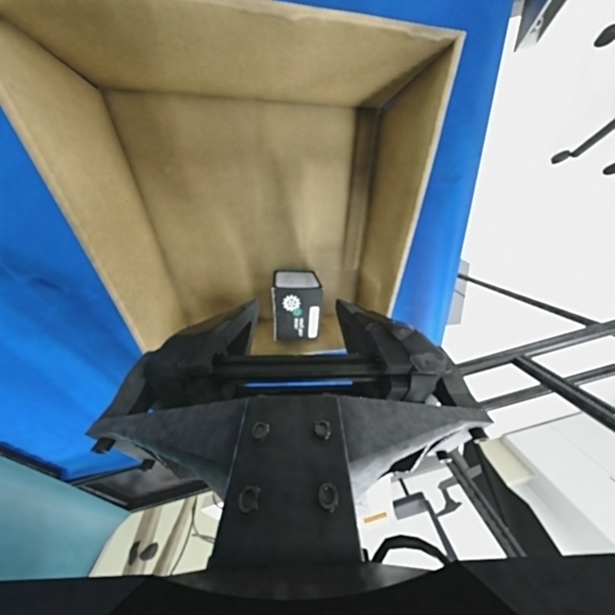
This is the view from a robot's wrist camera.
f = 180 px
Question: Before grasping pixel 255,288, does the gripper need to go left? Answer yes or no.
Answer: Yes

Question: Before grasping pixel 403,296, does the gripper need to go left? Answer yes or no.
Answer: No

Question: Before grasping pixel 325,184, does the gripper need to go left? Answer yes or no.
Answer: No

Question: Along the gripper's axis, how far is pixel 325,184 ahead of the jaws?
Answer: About 2.9 inches

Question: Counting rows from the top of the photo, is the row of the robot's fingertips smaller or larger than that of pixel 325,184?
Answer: Larger

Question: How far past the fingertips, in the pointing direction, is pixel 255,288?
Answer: About 1.9 inches

